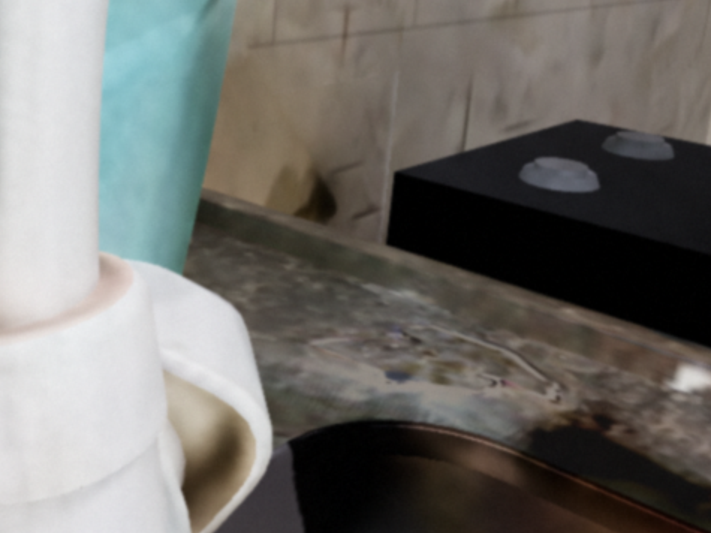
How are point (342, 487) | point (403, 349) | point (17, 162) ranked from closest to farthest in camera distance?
point (17, 162)
point (342, 487)
point (403, 349)

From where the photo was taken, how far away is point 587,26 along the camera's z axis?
6.651ft

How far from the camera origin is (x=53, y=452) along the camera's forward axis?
0.095 meters

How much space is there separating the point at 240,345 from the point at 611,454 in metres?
0.367

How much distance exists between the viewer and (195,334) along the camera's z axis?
5.85 inches

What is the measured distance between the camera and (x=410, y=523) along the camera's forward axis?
1.668 ft

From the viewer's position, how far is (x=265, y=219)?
0.705m

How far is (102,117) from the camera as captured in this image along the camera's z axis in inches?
13.97

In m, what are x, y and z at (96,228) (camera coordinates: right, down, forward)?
(-0.027, -0.004, 0.101)

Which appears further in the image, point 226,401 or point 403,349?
point 403,349

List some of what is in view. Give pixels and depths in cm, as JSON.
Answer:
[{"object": "white tap", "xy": [24, 304], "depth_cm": 9.4}]

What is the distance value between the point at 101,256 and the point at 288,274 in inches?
21.64

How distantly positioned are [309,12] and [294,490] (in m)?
0.891

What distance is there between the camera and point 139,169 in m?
0.380

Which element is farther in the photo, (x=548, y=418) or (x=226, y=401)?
(x=548, y=418)

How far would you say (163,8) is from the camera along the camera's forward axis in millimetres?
340

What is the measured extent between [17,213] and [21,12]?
1.9cm

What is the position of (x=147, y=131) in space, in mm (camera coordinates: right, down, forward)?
(-79, -52, 372)
